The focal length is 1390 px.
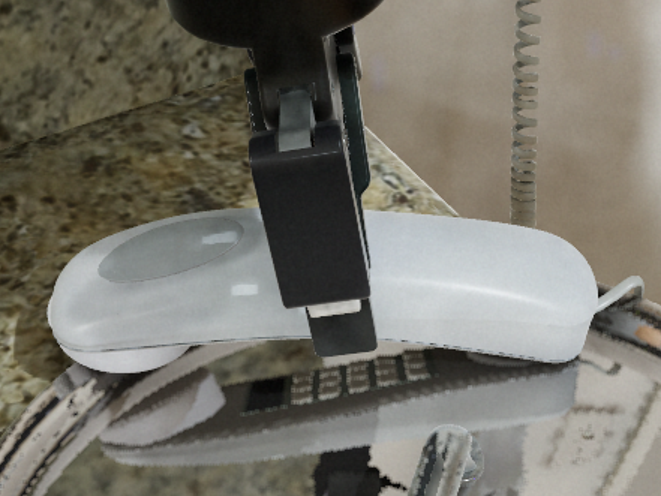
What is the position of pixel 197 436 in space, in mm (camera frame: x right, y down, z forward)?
(-47, 66, 488)

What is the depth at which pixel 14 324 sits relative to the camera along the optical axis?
55.6cm

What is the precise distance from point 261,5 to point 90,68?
0.895ft

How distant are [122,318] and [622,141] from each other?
50.4cm

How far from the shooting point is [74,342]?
0.499m

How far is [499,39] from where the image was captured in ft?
2.640

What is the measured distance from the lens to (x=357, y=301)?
44.0cm

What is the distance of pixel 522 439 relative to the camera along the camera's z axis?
478mm

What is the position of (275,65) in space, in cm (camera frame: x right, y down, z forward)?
(-1.6, -5.4, 40.8)

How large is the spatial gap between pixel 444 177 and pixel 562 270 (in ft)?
1.110

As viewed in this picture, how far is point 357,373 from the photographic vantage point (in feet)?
1.672

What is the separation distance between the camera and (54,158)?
0.646 meters

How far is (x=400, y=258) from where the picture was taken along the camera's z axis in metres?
0.495

